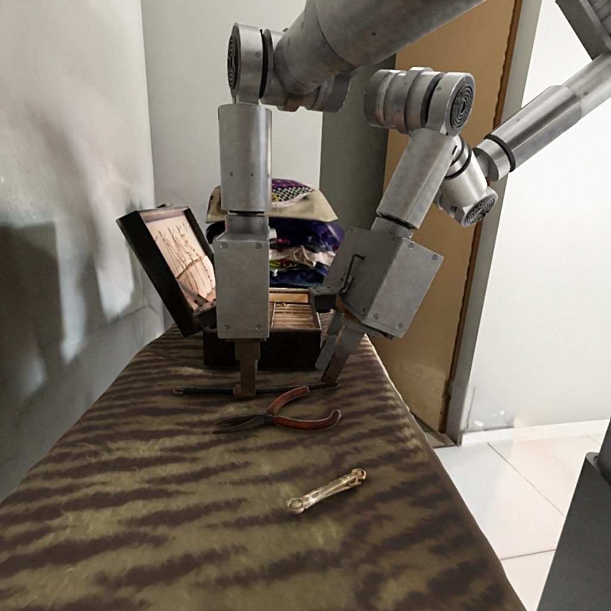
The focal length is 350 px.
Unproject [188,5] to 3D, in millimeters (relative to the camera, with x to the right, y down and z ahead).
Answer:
(-319, -818, 952)

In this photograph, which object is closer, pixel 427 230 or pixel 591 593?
pixel 591 593

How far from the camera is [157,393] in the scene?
38.1 centimetres

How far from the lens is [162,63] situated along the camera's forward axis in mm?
977

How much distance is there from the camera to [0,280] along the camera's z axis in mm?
383

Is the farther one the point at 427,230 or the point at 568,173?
the point at 427,230

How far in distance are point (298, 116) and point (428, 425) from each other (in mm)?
1487

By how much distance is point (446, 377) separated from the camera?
1613 millimetres

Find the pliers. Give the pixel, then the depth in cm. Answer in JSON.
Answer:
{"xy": [329, 421], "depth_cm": 33.4}

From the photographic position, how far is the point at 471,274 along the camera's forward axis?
1456mm

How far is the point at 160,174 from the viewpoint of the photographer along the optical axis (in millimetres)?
1054

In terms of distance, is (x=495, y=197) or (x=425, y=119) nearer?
(x=425, y=119)

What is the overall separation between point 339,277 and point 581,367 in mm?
1738

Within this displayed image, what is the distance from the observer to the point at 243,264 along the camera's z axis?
0.921 ft

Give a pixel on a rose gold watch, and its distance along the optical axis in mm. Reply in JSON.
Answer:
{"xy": [187, 391], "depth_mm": 379}

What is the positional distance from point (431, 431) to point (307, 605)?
1.683 meters

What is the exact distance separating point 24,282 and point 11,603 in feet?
1.176

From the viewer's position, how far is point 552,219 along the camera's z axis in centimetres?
135.0

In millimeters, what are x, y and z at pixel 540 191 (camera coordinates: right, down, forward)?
(879, -424, 1306)

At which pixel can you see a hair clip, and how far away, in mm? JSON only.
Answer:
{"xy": [336, 487], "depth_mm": 254}
